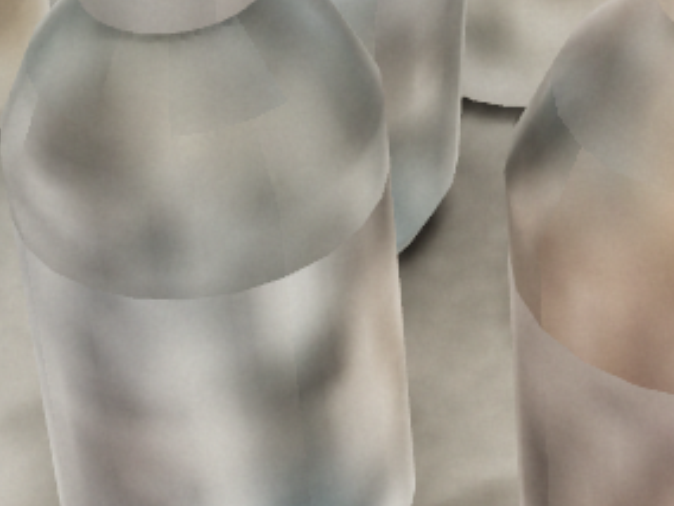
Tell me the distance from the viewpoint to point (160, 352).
~627 millimetres
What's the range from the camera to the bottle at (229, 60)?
~605 millimetres
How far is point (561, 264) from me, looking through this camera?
~567 millimetres
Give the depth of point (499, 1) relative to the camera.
~791 millimetres
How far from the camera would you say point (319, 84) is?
~613 millimetres
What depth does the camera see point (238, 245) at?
~611 millimetres
